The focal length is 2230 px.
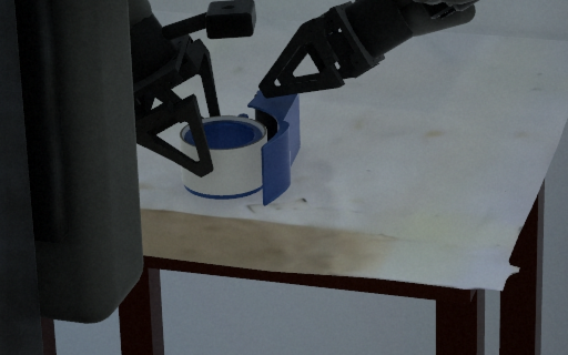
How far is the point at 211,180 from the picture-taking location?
2.027 m

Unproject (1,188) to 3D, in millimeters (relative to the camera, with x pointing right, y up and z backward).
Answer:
(-189, -7, -1494)

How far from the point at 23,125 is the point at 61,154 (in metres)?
0.055

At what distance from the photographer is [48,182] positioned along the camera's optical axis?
1562 mm

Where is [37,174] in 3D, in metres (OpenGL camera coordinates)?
(-0.173, 0.002, -1.562)

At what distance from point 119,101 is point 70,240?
10.5cm

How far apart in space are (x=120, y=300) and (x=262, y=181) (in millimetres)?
393

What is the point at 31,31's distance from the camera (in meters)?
1.516

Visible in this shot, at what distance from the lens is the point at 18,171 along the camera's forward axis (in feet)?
4.980

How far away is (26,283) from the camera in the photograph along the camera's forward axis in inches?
61.05

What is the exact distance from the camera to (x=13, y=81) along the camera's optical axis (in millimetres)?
1495

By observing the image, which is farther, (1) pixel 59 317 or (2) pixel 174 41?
(2) pixel 174 41

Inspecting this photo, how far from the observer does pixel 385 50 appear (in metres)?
2.096

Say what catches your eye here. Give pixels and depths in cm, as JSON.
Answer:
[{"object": "blue tape dispenser", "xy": [283, 153], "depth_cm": 203.0}]

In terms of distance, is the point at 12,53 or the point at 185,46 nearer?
the point at 12,53

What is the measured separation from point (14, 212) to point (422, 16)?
0.656 m

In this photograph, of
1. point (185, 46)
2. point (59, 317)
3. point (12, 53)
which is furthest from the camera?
point (185, 46)

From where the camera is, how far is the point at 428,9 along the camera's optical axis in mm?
2049
